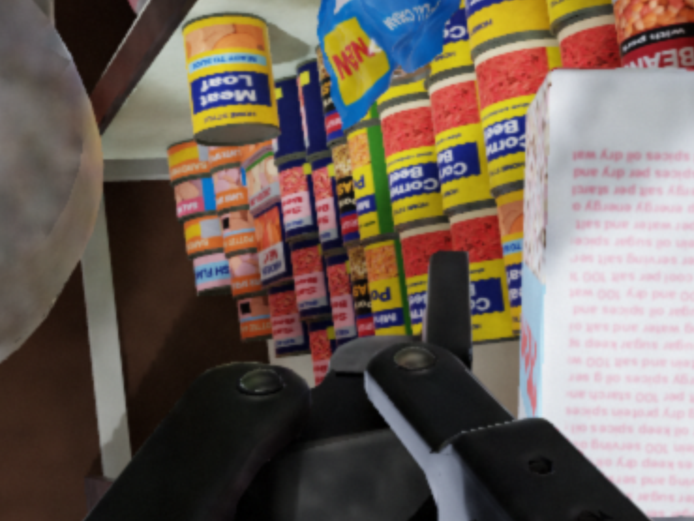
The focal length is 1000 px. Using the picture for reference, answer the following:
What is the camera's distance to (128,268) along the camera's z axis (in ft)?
3.897

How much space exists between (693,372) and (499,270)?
491 millimetres

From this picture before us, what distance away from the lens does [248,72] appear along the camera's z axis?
2.462 ft

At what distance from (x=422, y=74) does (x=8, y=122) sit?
0.445 meters

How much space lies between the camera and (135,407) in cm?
116.7

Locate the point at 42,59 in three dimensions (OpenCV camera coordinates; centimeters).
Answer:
(-7.0, -4.6, 23.6)

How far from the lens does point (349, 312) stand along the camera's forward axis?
86.8 centimetres

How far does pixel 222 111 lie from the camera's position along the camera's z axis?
0.744 metres

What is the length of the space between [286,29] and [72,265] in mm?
559

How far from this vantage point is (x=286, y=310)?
0.984 metres

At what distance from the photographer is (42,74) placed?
9.24 inches

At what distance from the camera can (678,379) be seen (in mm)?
142

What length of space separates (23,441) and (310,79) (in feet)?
1.729

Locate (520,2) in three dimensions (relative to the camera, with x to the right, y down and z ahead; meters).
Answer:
(0.103, -0.153, 0.585)

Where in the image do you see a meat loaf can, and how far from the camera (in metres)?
(220, 98), 0.745 metres

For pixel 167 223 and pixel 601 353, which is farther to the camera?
pixel 167 223

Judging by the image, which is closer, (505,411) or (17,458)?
(505,411)

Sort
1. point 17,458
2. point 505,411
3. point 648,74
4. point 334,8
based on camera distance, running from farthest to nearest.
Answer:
point 17,458 > point 334,8 > point 648,74 > point 505,411
